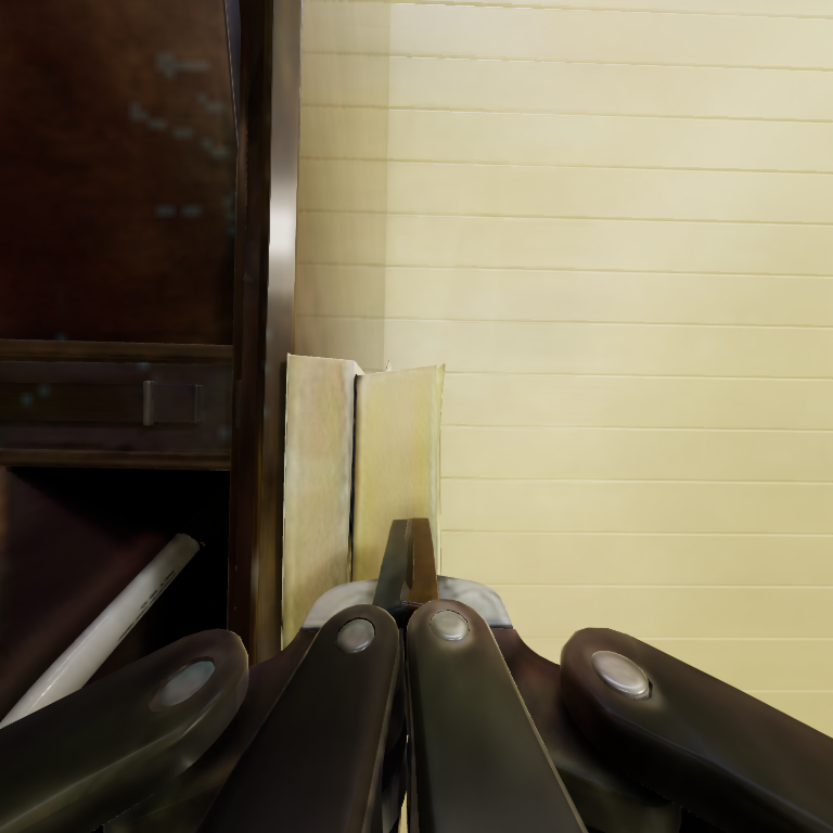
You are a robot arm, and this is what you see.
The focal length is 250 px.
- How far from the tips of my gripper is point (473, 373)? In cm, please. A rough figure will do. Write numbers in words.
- thirty-four centimetres
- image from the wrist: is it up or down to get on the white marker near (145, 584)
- down
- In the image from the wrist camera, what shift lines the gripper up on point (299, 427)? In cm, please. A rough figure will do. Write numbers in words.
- left: four centimetres / up: four centimetres
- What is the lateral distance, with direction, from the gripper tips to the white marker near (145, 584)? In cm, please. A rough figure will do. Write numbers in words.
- left: fifteen centimetres
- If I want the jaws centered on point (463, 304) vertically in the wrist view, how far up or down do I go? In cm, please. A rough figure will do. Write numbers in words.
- up: twenty-two centimetres
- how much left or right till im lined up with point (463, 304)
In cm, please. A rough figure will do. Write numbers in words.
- right: eight centimetres
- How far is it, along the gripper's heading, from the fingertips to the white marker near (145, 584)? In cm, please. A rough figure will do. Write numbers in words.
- six centimetres
